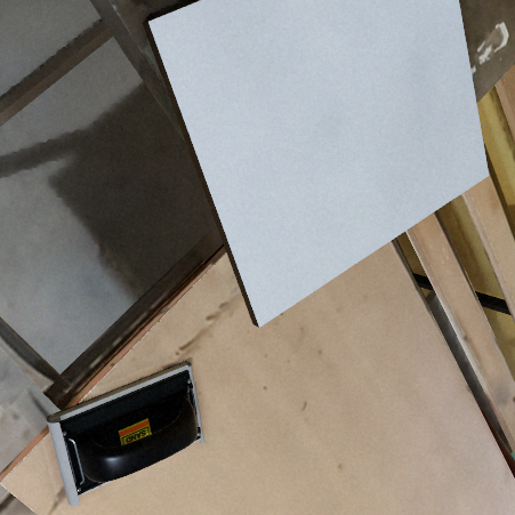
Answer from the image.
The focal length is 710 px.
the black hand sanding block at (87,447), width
9 cm
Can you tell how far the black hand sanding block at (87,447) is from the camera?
76 cm
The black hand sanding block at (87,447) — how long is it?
17 cm
